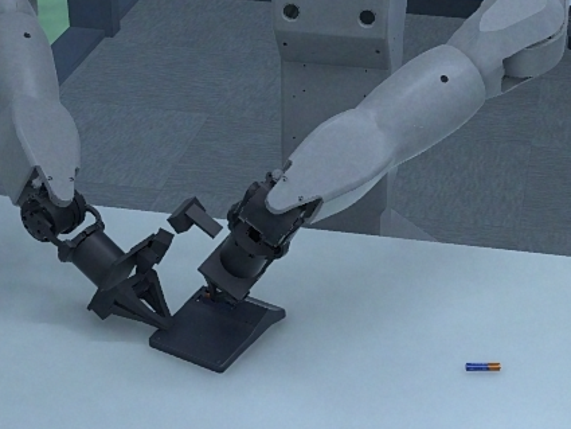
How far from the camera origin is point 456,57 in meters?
1.66

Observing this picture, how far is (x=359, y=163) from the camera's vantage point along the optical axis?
1586mm

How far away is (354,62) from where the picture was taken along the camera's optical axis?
213.6 cm

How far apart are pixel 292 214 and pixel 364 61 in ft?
2.06

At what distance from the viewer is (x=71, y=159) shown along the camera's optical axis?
5.839ft

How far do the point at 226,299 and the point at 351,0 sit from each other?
0.56 meters

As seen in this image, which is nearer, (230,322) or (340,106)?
(230,322)

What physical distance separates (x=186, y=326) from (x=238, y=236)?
17.8cm

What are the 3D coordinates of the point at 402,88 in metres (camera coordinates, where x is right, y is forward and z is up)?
(0.144, 1.631, 0.156)

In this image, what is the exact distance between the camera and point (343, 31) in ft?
6.76

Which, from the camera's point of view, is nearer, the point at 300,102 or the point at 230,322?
the point at 230,322

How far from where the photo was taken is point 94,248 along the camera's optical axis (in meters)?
1.73

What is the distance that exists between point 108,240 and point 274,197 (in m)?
0.30

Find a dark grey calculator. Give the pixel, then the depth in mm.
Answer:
(233, 332), 1721 mm

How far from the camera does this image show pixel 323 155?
158.0cm

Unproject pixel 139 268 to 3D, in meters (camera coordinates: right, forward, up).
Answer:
(-0.190, 1.740, -0.070)

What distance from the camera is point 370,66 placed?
2.14 meters

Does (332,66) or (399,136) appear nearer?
(399,136)
